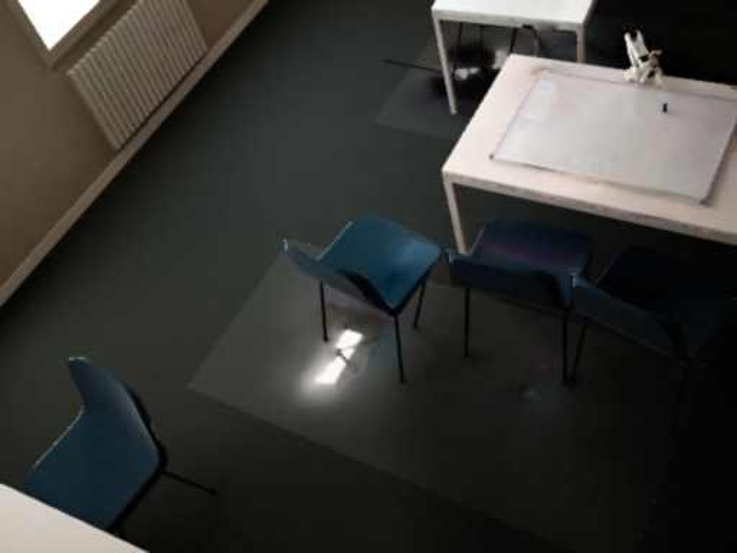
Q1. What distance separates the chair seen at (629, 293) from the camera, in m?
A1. 3.47

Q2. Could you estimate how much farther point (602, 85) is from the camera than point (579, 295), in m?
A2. 0.58

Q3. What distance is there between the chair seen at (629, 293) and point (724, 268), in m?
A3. 0.78

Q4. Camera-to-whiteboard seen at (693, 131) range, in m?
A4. 3.52

